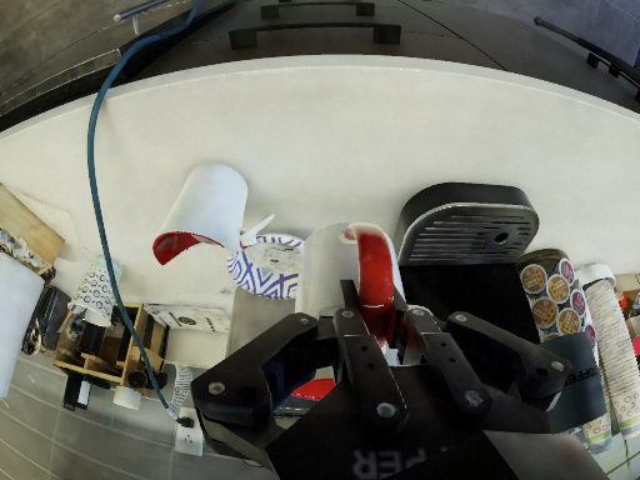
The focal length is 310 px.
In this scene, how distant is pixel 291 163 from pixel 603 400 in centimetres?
41.1

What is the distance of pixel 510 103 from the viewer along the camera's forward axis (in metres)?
0.253

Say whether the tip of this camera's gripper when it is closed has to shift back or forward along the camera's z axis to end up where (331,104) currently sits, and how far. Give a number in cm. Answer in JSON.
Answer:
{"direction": "forward", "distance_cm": 10.2}

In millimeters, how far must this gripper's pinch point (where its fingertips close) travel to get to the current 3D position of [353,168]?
198

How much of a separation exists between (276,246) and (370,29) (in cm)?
35.2

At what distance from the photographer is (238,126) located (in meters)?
0.289

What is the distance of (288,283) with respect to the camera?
0.486 meters

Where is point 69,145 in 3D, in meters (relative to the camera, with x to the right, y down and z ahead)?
(-0.319, -0.120, 0.285)

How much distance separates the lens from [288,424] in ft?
1.563

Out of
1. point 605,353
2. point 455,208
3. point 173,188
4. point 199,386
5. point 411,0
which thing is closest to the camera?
point 199,386

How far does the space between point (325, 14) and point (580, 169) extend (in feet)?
1.639

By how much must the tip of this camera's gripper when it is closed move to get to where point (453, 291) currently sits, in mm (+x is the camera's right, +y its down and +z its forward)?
(155, 38, 215)

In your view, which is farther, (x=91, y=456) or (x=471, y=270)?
(x=91, y=456)

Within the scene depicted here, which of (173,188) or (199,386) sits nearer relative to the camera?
(199,386)

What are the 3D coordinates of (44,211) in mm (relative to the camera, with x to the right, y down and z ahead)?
(-472, -48, 372)

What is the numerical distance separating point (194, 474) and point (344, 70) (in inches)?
30.56

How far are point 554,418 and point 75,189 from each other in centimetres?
62.7

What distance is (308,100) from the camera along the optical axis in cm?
26.8

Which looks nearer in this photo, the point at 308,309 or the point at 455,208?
the point at 308,309

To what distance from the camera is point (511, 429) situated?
6.0 cm

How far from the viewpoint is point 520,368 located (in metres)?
0.087

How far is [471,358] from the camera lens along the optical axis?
4.60 inches

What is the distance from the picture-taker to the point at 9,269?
397 millimetres

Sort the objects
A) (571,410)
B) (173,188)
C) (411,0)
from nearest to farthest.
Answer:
(571,410)
(173,188)
(411,0)

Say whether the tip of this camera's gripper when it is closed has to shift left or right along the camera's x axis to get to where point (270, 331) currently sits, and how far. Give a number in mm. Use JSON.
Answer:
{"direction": "left", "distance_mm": 43}

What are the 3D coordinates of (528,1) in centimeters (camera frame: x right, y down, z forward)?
(77.5, -88.7, 70.2)

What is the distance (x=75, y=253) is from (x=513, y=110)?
2.399 ft
